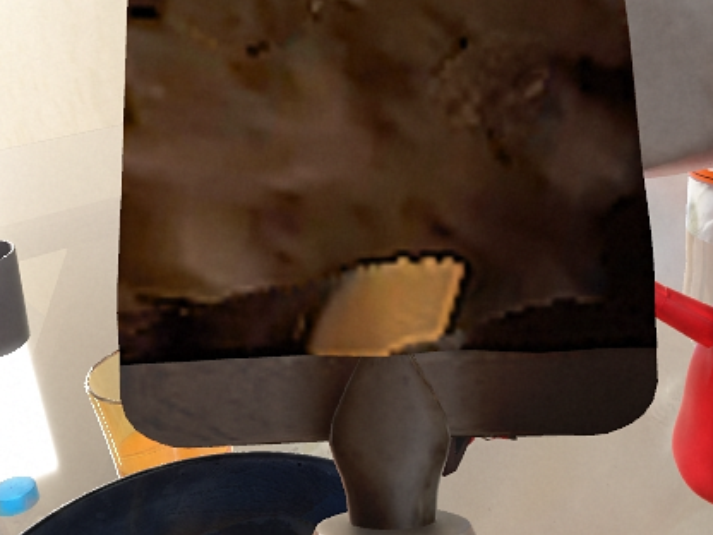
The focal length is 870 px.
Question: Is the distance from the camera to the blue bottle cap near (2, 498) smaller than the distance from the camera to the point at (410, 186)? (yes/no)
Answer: No.

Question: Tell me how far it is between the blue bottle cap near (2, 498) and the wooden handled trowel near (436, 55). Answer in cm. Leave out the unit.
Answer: 55.8

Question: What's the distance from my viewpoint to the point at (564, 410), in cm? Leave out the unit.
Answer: 9.9

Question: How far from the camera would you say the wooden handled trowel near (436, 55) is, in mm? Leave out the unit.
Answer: 103

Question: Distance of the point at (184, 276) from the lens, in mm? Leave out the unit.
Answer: 98

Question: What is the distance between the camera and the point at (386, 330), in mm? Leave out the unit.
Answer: 100

